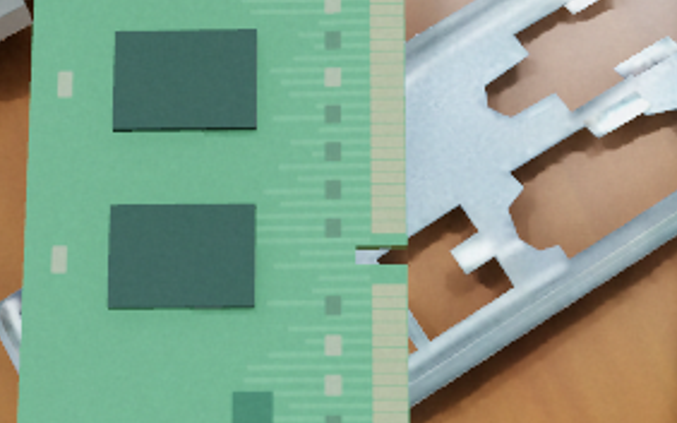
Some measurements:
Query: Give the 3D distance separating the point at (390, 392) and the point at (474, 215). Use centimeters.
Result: 12.6 cm
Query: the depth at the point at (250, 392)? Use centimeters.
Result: 11.7 cm
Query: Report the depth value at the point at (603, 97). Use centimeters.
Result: 24.7 cm
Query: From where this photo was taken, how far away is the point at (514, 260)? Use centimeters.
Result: 23.8 cm
